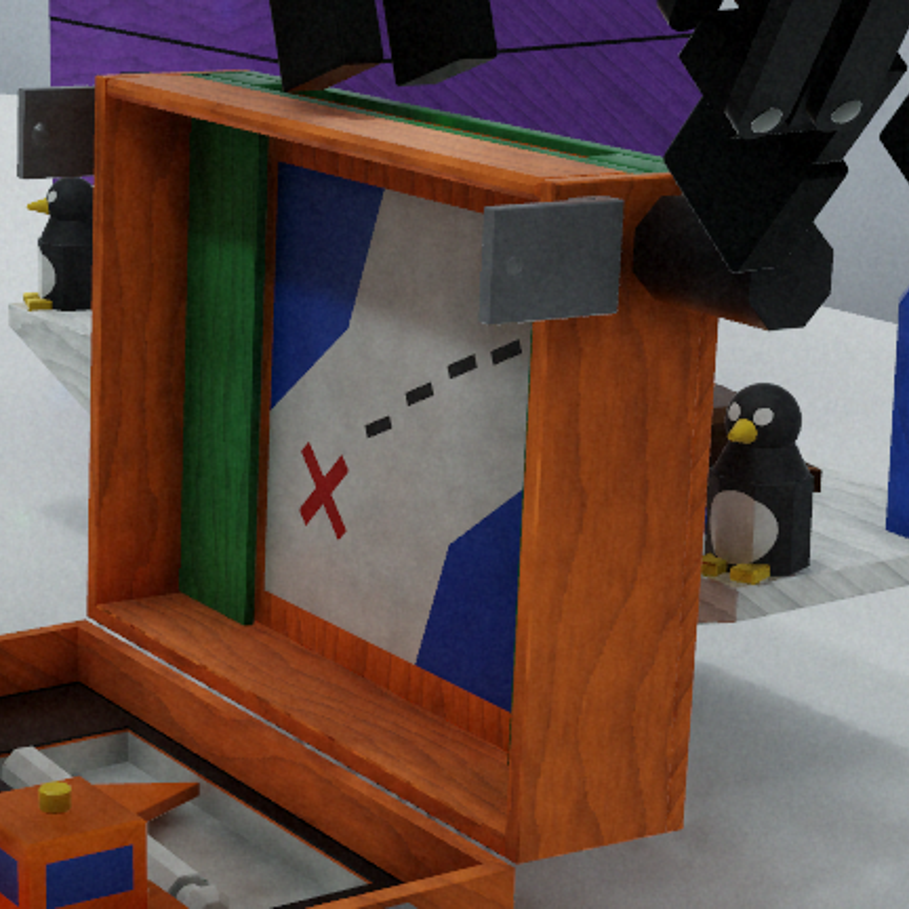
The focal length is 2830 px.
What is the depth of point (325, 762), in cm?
39.8
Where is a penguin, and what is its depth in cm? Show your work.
Position in the image: (756, 548)
Endpoints: (754, 584), (768, 383)
Apparent span = sqrt((768 - 754)**2 + (584 - 383)**2) = 201 px
Actual span ~ 2.9 cm
Distance = focal length * actual span / apparent span = 2830 * 2.9 / 201 = 40.8 cm
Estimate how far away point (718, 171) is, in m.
0.312
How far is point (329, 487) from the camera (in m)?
0.428
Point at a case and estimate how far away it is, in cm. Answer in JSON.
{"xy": [659, 299], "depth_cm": 35.1}
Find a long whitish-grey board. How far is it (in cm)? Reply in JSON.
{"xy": [846, 543], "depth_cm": 42.3}
